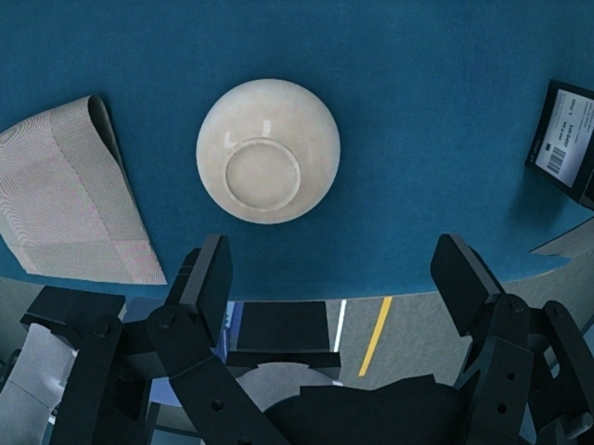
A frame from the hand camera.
The grey placemat at x=61, y=189 sits deeper in the scene than the cream bowl at x=286, y=143, by 2.4 in.
Point x=391, y=141 appears at a camera distance of 8.7 in.
Point x=406, y=273 sits 11.9 in from the camera.
distance from point x=560, y=69 to the cream bowl at x=286, y=143 is roughly 11.7 in
